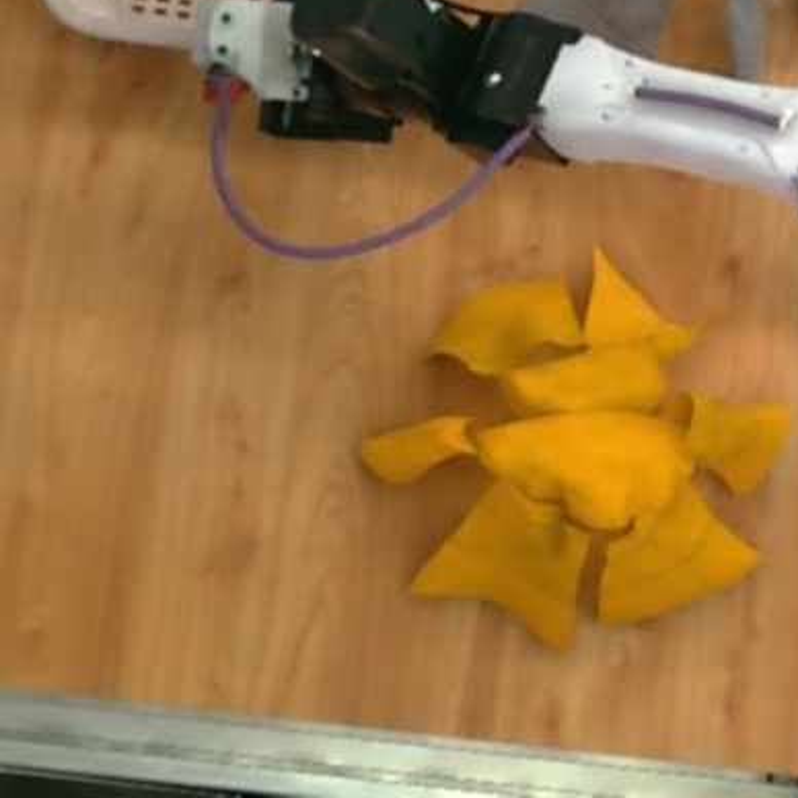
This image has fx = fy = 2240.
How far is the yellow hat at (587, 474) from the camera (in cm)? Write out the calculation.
Actual size ≈ 24.3 cm
Opposite edges: (511, 283), (645, 616)
Size in the image = √((645 - 511)² + (616 - 283)²) = 359 px
Distance from the camera = focal length · actual size / size in the image = 2240 · 24.3 / 359 = 151.6 cm
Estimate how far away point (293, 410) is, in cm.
153.8
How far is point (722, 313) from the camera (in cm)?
156.9
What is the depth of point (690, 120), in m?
1.232
